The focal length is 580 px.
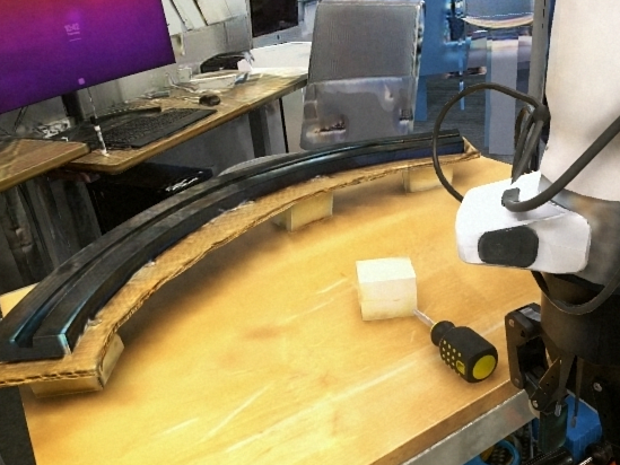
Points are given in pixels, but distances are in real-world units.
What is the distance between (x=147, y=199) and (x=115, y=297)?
1.642m

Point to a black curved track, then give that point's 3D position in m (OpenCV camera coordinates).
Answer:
(60, 333), at (-0.194, 0.079, 0.451)

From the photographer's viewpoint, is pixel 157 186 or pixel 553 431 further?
pixel 157 186

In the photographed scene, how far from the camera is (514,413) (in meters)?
0.480

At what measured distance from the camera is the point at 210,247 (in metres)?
0.614

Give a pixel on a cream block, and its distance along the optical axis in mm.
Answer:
(385, 279), 536 mm

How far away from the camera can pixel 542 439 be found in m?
0.417

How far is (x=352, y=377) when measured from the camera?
0.486m

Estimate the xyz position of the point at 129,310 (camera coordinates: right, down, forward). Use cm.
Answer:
(-15.9, 6.9, 51.1)

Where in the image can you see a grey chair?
(369, 55)

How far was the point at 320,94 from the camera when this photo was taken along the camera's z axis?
7.092 feet

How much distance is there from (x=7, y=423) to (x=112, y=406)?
1.574 metres

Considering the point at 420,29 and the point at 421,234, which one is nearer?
the point at 421,234

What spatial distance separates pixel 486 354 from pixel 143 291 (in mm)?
307

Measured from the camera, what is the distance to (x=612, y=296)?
0.300 metres

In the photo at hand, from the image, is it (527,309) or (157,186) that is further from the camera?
(157,186)

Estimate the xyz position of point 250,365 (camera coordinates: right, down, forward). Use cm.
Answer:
(-5.3, 11.8, 51.6)

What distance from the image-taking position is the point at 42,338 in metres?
0.451

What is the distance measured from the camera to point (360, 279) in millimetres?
541

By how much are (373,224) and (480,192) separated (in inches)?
15.45
